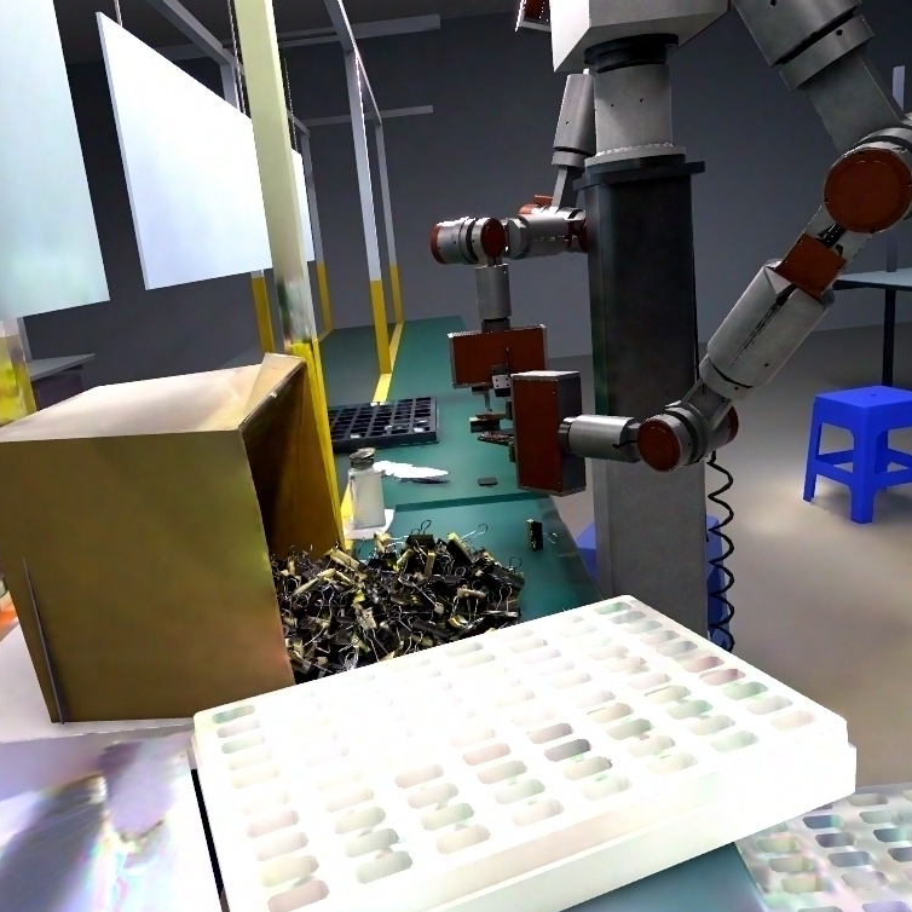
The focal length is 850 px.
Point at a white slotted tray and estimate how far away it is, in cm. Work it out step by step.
Position in the image: (386, 768)
Endpoints: (217, 858), (806, 697)
Size in the image = √((806 − 217)² + (858 − 697)²) = 611 px
Physical size ≈ 49.1 cm
Depth = focal length × physical size / size in the image = 850 × 49.1 / 611 = 68.3 cm
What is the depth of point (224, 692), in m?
0.854
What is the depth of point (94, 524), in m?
0.808
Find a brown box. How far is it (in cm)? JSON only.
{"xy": [123, 596], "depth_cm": 83.0}
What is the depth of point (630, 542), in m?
1.249
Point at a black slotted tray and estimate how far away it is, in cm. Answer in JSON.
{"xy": [356, 420], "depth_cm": 223.2}
